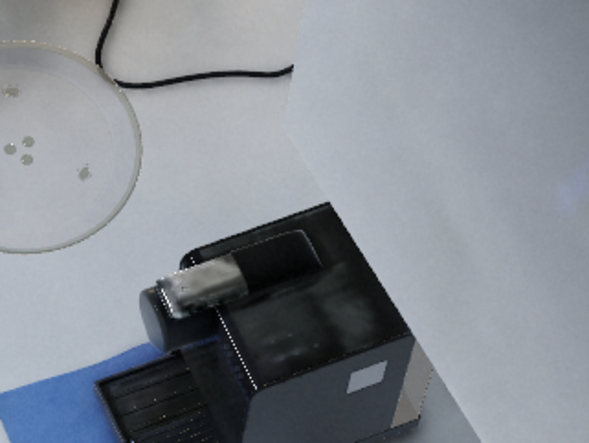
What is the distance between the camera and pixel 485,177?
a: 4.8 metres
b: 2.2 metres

b

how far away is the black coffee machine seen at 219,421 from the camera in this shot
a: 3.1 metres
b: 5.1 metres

a

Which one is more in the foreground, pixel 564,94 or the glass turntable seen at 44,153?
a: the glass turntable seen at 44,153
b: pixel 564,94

b

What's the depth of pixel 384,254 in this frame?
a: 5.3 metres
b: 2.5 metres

b

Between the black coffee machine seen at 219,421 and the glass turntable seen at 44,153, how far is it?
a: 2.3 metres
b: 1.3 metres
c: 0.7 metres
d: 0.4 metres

d

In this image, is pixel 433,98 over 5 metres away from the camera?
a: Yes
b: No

b

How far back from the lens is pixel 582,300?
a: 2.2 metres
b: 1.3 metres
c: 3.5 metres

a

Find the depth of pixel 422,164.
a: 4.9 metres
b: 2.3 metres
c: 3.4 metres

b

